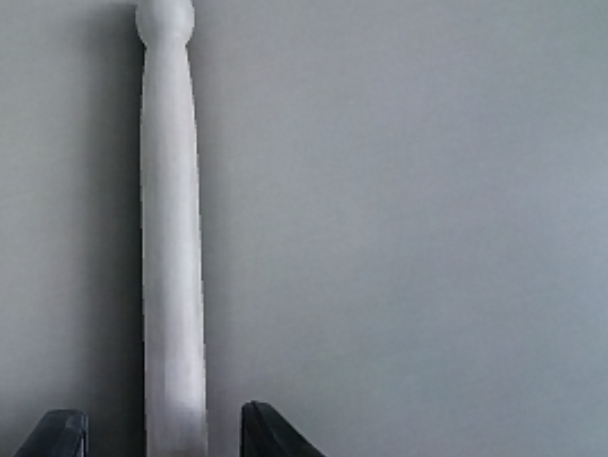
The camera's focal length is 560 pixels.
[request] distance from camera to the spot at pixel (x=59, y=322)?
[reply] That's 13.0 cm.
[request] Checking: how far is the spot at pixel (x=586, y=148) from my camera right now?
[reply] It's about 18.3 cm away.
[request] Of the two, the spot at pixel (x=514, y=152) and the spot at pixel (x=261, y=349), which is closest to the camera?
[reply] The nearer one is the spot at pixel (x=261, y=349).
[request] how far is it the spot at pixel (x=195, y=455) to the spot at pixel (x=254, y=64)
[reply] Best guess: 10.4 cm.
[request] Given the spot at pixel (x=195, y=455) and the spot at pixel (x=254, y=64), return the one closer to the camera.
[reply] The spot at pixel (x=195, y=455) is closer.
